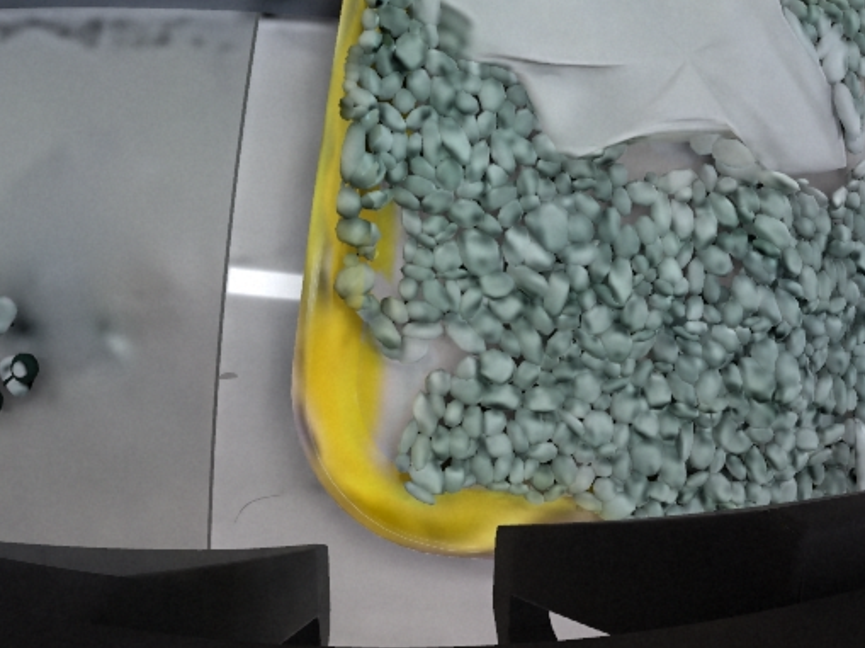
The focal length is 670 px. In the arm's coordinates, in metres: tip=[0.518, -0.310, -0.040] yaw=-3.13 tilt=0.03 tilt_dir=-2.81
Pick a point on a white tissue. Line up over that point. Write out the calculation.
White tissue: pixel (675, 48)
Going straight down, the gripper lands at: (398, 475)
Gap right in the picture ≈ 0.064 m
Gap up in the picture ≈ 0.101 m
Picture right, in the arm's axes = (cos(yaw), sin(yaw)) = (cos(-3.13), sin(-3.13)) = (-1.000, -0.012)
Picture up, in the arm's axes = (-sin(yaw), cos(yaw)) = (0.012, -1.000)
Move = gap right × picture right + gap up × picture up = 0.064 × (-1.000, -0.012) + 0.101 × (0.012, -1.000) = (-0.063, -0.102) m
New position = tip + move = (0.518, -0.310) + (-0.063, -0.102) = (0.455, -0.412) m
Length of the move = √((-0.063)² + (-0.102)²) = 0.120 m
Lined up already (within 0.02 m)? 0.120 ≥ 0.02, so no
